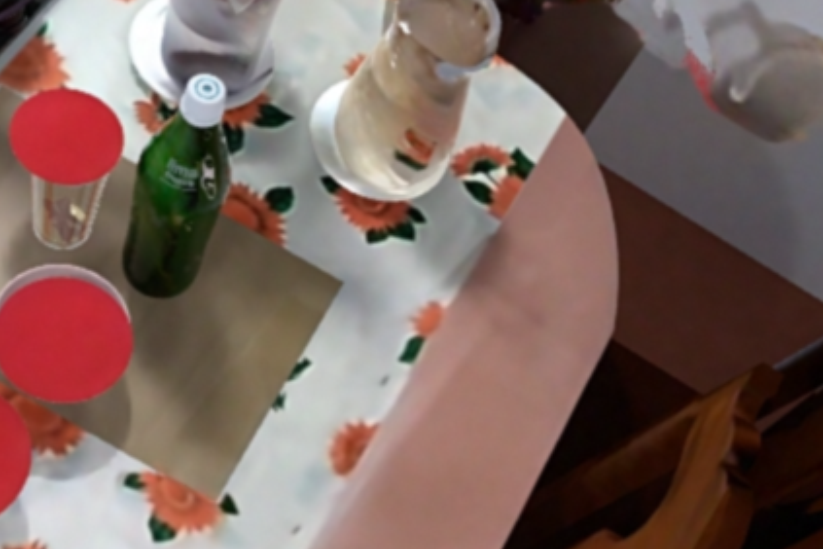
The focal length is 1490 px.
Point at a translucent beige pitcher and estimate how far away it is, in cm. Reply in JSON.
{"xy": [417, 51], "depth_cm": 141.9}
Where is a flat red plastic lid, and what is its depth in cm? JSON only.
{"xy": [55, 150], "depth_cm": 137.1}
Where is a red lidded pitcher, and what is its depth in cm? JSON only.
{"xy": [238, 45], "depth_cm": 153.3}
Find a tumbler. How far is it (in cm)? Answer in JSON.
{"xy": [65, 209], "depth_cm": 140.7}
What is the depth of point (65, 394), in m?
1.340
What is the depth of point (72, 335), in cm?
136.7
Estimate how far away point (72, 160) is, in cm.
137.2
